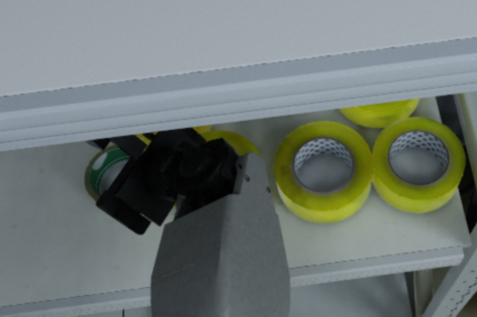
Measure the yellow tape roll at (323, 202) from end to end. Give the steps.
Physical size ≈ 14.0 cm
Edge pixels: (323, 121), (323, 223)
Apparent size = 223 − 121 = 102 px
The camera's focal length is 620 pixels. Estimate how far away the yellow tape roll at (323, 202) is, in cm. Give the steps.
Distance from the camera = focal length × physical size ÷ apparent size = 620 × 14.0 ÷ 102 = 85.1 cm
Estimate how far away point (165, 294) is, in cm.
51.7
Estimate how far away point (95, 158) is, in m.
0.841
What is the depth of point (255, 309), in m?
0.502
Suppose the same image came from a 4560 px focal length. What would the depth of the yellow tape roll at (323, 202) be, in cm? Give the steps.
Distance from the camera = focal length × physical size ÷ apparent size = 4560 × 14.0 ÷ 102 = 625.9 cm
